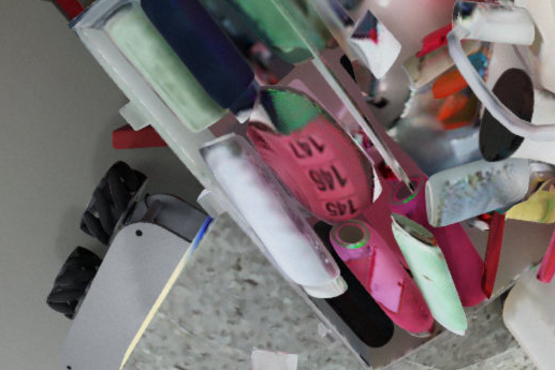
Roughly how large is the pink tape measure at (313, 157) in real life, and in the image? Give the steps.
True span ≈ 4.5 cm
Edge pixels: (257, 92), (361, 212)
Apparent span = sqrt((361 - 257)^2 + (212 - 92)^2) = 159 px
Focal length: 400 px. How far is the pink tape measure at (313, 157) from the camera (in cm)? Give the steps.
Depth = focal length * true span / apparent span = 400 * 4.5 / 159 = 11.3 cm
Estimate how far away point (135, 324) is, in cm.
71.3
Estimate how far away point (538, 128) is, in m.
0.065
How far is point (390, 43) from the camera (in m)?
0.105
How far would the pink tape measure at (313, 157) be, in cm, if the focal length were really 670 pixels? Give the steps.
Depth = focal length * true span / apparent span = 670 * 4.5 / 159 = 19.0 cm
